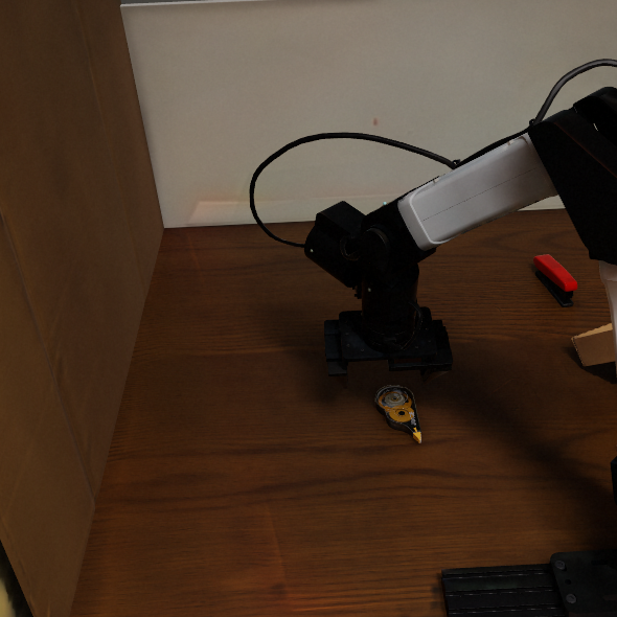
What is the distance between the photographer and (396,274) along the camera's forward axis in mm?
881

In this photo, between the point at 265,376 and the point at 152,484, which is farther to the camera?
the point at 265,376

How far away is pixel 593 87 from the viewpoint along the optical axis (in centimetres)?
137.1

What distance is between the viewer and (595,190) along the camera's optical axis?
65.5cm

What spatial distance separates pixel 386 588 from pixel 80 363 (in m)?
0.394

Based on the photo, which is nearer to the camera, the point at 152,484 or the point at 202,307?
the point at 152,484

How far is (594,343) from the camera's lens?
1094 millimetres

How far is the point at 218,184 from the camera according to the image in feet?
4.737

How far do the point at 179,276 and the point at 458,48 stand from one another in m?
0.531

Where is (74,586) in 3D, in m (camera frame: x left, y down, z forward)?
(0.228, 0.271, 0.888)

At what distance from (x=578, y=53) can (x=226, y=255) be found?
607 millimetres

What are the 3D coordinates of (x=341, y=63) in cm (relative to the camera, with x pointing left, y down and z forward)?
(-4.9, -36.1, 134.2)

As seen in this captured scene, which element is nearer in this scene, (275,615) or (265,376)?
(275,615)

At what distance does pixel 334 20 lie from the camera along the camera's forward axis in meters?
1.307

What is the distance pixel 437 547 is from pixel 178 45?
80.9 cm

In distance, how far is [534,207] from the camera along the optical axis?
1481 millimetres

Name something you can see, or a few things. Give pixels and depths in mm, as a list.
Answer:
- correction tape dispenser (406, 414): 1061 mm
- red stapler (562, 281): 1236 mm

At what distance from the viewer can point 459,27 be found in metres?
1.317
